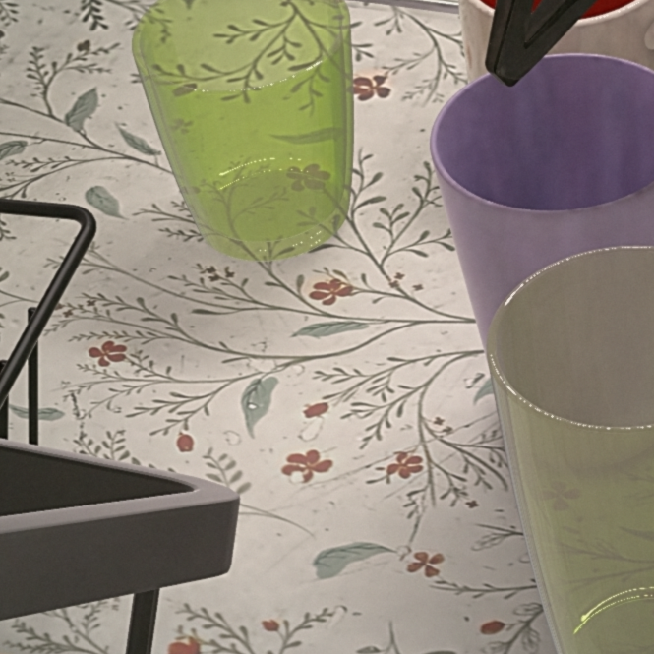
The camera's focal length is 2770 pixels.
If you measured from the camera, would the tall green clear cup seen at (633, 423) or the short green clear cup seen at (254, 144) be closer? Pretty sure it's the tall green clear cup.
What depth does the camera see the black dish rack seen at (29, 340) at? Maybe 88.2 cm.
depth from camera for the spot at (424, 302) Close to 105.8 cm.
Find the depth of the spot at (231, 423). The spot at (231, 423) sits about 102.0 cm away.
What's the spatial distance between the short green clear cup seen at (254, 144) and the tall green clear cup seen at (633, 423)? Somewhere around 21.9 cm.
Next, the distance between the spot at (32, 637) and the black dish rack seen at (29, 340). Roughly 12.3 cm.
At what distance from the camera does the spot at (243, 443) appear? About 101.1 cm.
